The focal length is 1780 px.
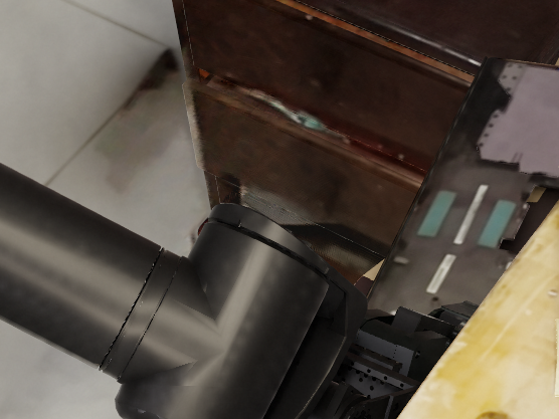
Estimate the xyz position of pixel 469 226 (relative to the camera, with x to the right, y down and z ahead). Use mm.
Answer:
(146, 13, 1372)

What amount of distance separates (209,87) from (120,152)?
46.3 cm

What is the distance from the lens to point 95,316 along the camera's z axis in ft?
3.050

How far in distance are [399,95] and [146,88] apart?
2.451ft

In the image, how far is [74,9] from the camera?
8.372ft

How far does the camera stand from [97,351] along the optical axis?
939 millimetres

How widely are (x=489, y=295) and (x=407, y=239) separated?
565mm

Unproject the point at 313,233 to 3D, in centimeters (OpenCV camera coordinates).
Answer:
(3.9, 2.8, 205.2)

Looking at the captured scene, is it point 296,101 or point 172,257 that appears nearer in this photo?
point 172,257

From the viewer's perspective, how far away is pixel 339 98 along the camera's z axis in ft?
5.984

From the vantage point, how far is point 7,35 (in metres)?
2.530

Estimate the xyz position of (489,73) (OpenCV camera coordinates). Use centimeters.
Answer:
(17.5, -11.3, 148.8)

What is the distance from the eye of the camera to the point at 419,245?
136.9 cm

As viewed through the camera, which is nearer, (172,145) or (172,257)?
(172,257)

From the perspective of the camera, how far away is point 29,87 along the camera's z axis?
2461 millimetres

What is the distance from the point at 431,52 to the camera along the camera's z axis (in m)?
1.673

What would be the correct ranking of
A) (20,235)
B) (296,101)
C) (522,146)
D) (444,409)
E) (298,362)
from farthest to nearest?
(296,101) > (522,146) > (298,362) > (20,235) > (444,409)

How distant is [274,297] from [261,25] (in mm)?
904

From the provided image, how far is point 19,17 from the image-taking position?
8.370 feet

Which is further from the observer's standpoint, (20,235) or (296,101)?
(296,101)

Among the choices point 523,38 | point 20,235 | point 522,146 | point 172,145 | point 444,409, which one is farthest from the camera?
point 172,145

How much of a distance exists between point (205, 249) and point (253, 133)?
97.1 cm

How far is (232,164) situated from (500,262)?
696mm
